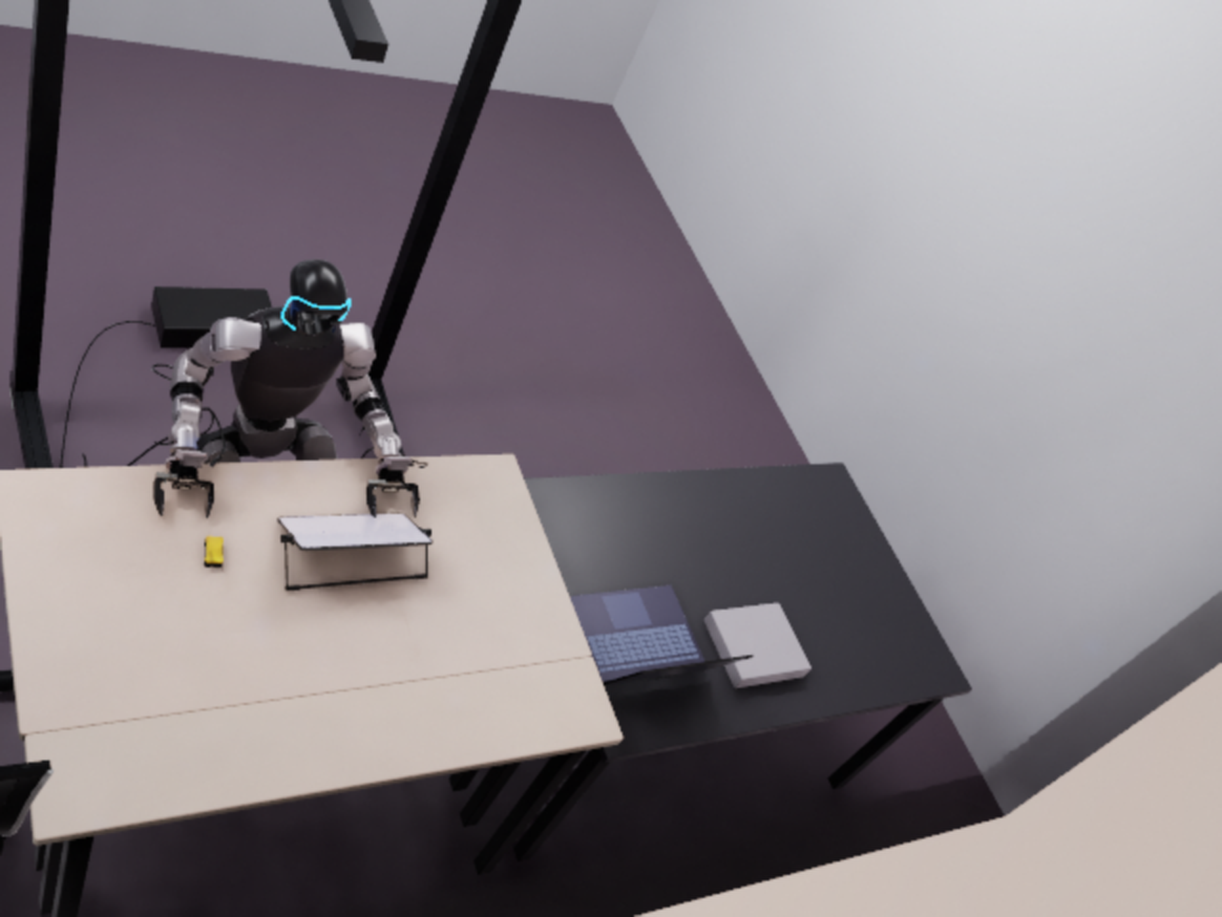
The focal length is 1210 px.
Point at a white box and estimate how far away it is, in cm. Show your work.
Pixel: (728, 627)
Opposite edges: (740, 607), (774, 681)
Size in the image = sqrt((774 - 740)^2 + (681 - 607)^2) = 81 px
Real size: about 20.5 cm
Depth = focal length * real size / size in the image = 1210 * 20.5 / 81 = 306.2 cm
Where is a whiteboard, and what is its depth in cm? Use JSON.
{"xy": [365, 535], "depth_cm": 257.9}
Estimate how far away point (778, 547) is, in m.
3.363
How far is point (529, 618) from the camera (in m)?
2.719
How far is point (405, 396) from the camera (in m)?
4.096
